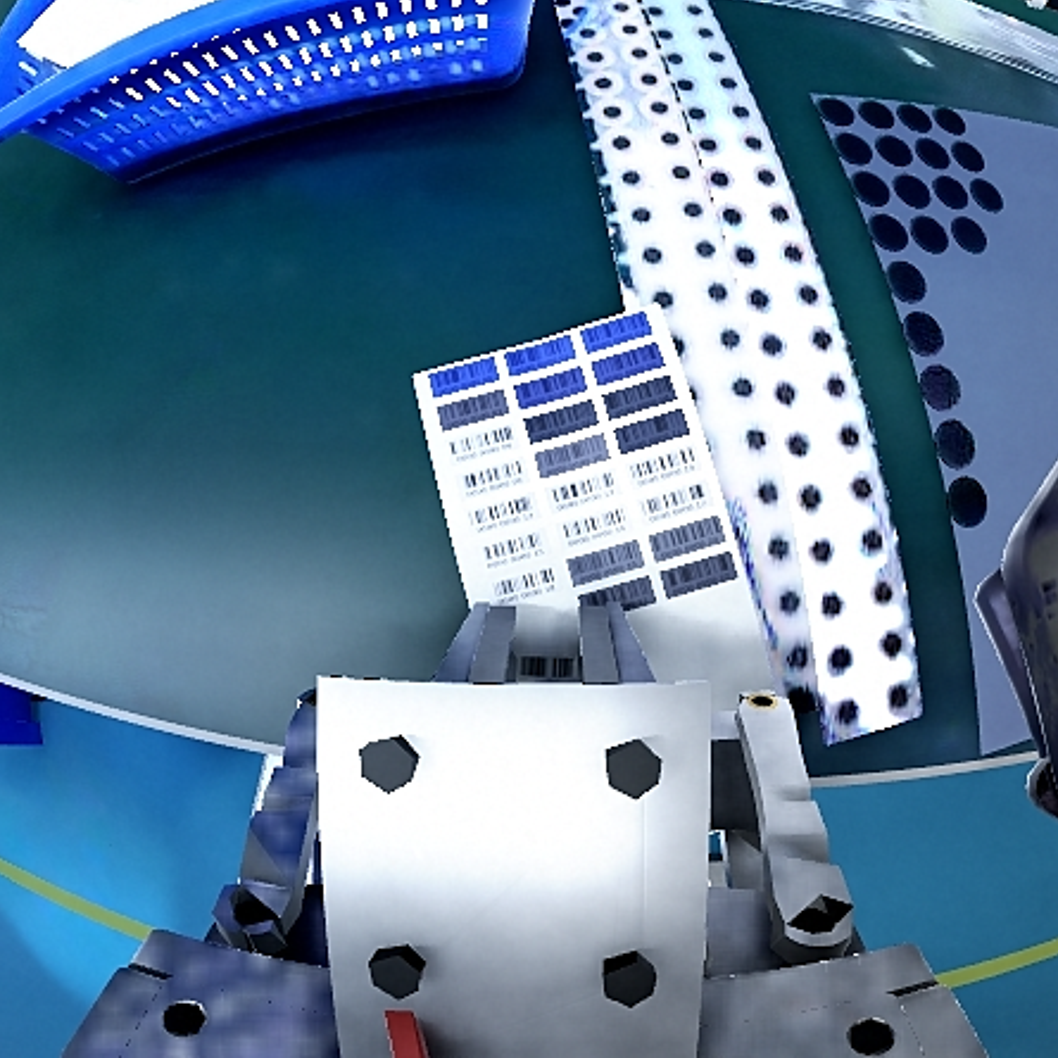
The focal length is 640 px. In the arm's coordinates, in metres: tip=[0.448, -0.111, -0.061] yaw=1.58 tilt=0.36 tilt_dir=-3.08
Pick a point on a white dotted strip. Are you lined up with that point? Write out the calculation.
White dotted strip: at (854, 602)
Going straight down, the gripper lands at: (548, 637)
Offset right in the picture: about 0.095 m
Offset up in the picture: about 0.007 m
Picture right, in the arm's axes = (cos(yaw), sin(yaw)) = (cos(1.58), sin(1.58)) = (-0.009, 1.000)
Picture up, in the arm's axes = (-sin(yaw), cos(yaw)) = (-1.000, -0.009)
Move = offset right * picture right + offset up * picture up = 0.095 * (-0.009, 1.000) + 0.007 * (-1.000, -0.009) = (-0.008, 0.095) m
Goal = tip + move = (0.448, -0.111) + (-0.008, 0.095) = (0.440, -0.016) m
Length of the move = sqrt((-0.008)^2 + 0.095^2) = 0.095 m
Lined up (within 0.02 m)? 0.095 >= 0.02, so no
